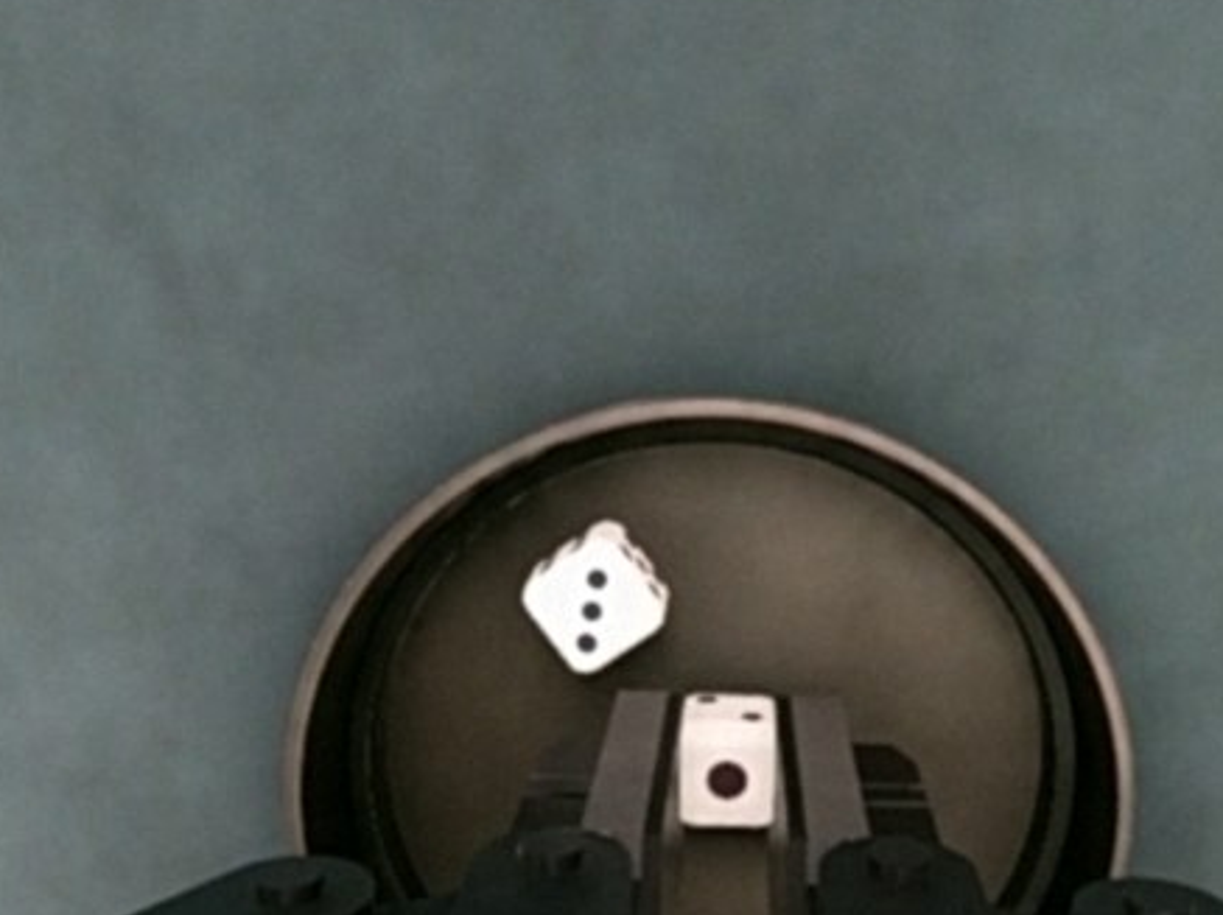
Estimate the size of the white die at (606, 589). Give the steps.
Real span ≈ 1.3 cm
Edge pixels: (545, 634), (646, 561)
Span in pixels = √((646 - 545)² + (634 - 561)²) = 125 px
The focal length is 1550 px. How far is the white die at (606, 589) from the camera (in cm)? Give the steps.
Depth = focal length · real span / span in pixels = 1550 · 1.3 / 125 = 16.1 cm
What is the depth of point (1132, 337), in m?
0.157
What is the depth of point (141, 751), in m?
0.170
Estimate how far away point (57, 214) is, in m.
0.154
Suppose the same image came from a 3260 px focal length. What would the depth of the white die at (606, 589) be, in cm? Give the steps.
Depth = focal length · real span / span in pixels = 3260 · 1.3 / 125 = 33.9 cm
